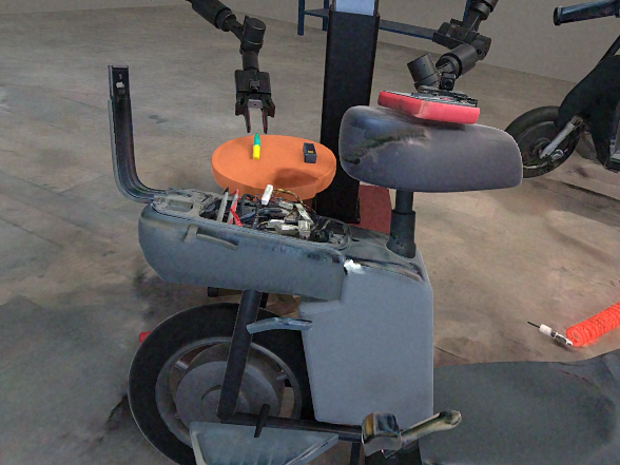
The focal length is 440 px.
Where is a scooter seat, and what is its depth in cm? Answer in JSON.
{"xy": [422, 165], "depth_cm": 57.1}
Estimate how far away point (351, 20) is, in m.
1.328
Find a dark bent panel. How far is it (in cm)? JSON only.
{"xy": [143, 194], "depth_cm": 70.6}
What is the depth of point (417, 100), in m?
0.577
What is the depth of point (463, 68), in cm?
112.1
